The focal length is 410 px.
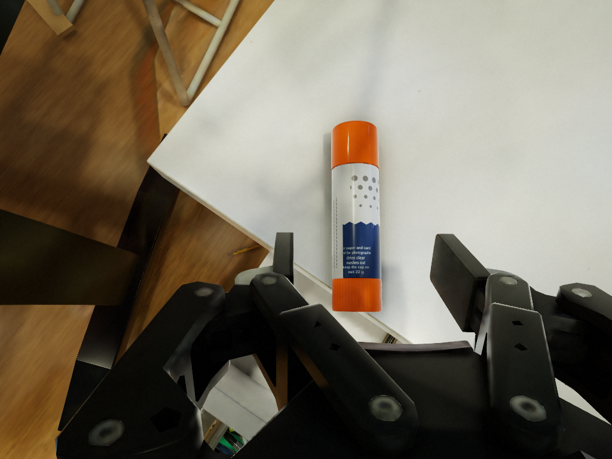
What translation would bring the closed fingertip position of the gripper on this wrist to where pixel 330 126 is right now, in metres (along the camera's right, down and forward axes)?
(-0.009, -0.072, 0.079)

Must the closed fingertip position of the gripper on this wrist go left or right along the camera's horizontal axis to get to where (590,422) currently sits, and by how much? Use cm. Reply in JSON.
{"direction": "right", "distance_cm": 3.3}

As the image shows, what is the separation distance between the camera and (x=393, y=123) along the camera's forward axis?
0.254 m

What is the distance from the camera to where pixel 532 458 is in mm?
71

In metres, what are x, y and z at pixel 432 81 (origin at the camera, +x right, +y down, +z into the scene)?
(0.080, -0.094, 0.260)

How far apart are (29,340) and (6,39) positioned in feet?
2.582

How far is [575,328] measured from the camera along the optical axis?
4.61 inches

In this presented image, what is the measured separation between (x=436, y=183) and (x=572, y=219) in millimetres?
84

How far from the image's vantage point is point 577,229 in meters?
0.246

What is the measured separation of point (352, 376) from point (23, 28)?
1.333 metres

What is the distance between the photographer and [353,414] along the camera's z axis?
0.072 meters

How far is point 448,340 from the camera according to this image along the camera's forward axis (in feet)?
0.764

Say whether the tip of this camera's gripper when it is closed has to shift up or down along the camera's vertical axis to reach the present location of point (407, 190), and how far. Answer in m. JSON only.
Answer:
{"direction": "up", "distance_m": 0.032}

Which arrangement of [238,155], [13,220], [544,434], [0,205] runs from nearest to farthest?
[544,434] → [238,155] → [13,220] → [0,205]

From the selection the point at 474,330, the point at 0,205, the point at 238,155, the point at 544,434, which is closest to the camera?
the point at 544,434

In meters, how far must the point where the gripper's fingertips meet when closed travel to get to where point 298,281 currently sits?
0.210

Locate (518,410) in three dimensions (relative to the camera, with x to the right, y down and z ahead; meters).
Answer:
(0.038, 0.032, 0.073)

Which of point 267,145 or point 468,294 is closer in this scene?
point 468,294

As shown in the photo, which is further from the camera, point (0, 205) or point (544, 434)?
point (0, 205)

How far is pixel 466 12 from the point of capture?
26.9 centimetres

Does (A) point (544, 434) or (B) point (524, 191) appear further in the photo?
(B) point (524, 191)

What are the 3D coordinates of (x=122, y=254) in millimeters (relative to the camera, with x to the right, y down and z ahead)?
(-328, 44, 732)

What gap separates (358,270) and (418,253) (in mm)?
49

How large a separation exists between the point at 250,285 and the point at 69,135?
3.547 ft

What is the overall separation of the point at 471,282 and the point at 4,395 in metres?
1.108

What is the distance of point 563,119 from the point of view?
25.8 centimetres

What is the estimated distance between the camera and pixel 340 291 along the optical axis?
0.700 feet
